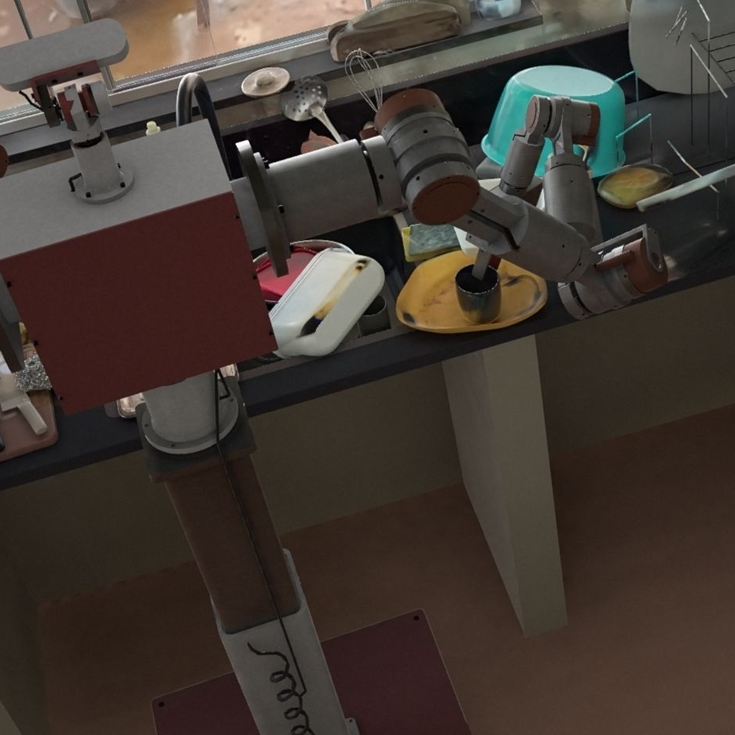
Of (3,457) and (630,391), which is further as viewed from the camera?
(630,391)

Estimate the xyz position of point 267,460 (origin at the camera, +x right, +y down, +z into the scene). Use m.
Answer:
(-0.234, 0.217, 3.293)

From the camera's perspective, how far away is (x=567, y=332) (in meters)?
3.235

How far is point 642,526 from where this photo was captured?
3.305 meters

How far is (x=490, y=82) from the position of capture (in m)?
2.700

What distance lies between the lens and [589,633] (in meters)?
3.118

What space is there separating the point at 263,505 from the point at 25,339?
75.2 centimetres

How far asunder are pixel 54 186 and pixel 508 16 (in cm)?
123.0

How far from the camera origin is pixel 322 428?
128.46 inches

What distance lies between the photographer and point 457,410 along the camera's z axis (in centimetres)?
317.9

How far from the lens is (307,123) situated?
267.2 cm

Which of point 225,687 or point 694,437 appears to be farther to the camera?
point 694,437

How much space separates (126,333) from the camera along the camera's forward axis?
1.732 metres

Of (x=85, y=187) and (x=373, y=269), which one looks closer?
(x=85, y=187)

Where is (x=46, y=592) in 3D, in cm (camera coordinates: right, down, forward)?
(-77.6, 54.4, 342.3)

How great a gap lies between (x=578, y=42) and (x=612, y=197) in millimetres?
341

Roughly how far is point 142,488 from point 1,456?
0.917 m
